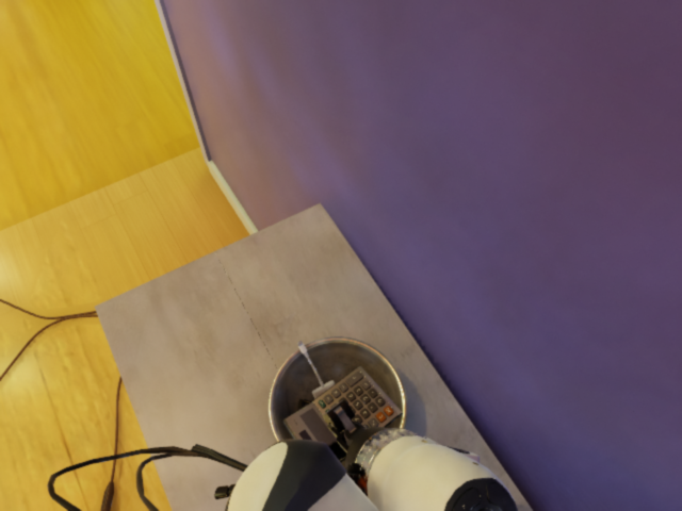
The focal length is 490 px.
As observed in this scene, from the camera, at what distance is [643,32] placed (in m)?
0.28

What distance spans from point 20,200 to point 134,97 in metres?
0.64

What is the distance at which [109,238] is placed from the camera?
1.80m

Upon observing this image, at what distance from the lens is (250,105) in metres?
1.07

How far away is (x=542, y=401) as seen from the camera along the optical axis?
58.1 centimetres

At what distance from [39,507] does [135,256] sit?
2.666 feet

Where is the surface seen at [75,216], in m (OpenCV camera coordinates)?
(-0.997, -0.146, 1.845)

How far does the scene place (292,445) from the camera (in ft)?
1.24

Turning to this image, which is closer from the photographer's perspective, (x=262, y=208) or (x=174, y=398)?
(x=174, y=398)

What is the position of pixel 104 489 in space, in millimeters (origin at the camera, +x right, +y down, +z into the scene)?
(-670, 663, 1395)

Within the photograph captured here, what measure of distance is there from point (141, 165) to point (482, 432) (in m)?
1.70

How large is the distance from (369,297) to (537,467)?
365mm

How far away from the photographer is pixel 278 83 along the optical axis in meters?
0.85

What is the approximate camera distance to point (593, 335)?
0.45 m

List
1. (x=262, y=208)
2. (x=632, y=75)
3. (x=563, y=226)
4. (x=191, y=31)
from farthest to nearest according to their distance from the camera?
1. (x=262, y=208)
2. (x=191, y=31)
3. (x=563, y=226)
4. (x=632, y=75)

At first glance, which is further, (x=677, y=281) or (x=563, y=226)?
(x=563, y=226)

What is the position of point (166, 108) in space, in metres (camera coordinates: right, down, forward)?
(-0.756, -0.640, 2.134)

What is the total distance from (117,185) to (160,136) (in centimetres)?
28.5

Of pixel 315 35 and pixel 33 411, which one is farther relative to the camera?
pixel 33 411

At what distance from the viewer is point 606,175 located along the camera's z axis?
0.35 meters

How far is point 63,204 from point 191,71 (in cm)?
82.1

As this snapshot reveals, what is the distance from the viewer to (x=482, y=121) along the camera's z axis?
44.3cm

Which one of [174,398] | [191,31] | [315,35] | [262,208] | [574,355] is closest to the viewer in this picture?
[574,355]
